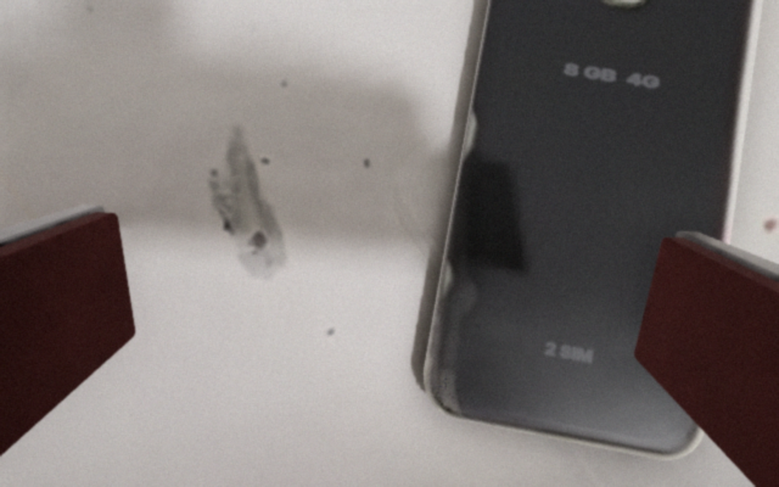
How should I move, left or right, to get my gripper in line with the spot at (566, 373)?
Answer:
right
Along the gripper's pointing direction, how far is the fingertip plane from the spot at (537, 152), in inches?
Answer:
1.8 inches
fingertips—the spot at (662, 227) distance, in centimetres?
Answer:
8.0 centimetres
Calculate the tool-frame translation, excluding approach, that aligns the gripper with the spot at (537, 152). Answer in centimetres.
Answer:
right: 3.9 centimetres; up: 1.8 centimetres
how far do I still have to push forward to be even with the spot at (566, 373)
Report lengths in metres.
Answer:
0.025 metres
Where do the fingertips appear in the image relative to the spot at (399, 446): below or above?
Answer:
above
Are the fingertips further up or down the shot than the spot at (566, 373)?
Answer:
up
